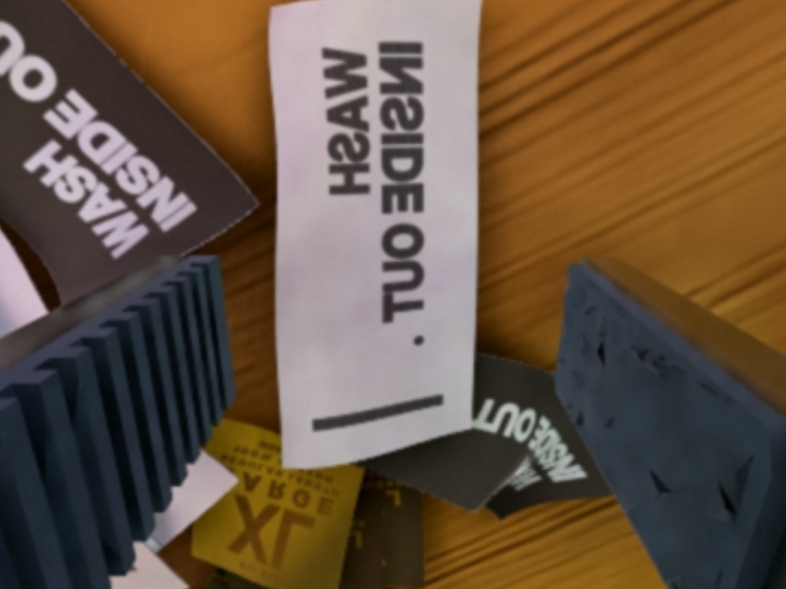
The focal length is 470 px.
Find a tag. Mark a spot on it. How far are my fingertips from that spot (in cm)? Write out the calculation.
Where the fingertips would meet: pixel (391, 330), depth ~ 7.4 cm
Tag: pixel (367, 160), depth ~ 8.6 cm
Forward = object depth - fingertip depth = 8.6 - 7.4 = 1.2 cm
Right of the fingertips ~ -0.5 cm
Down from the fingertips ~ -2.9 cm
Straight-line distance = sqrt(forward**2 + right**2 + down**2) = sqrt(1.2**2 + (-0.5)**2 + (-2.9)**2) = 3.2 cm
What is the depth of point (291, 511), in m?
0.11
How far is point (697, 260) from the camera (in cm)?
10.3
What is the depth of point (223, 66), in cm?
9.0
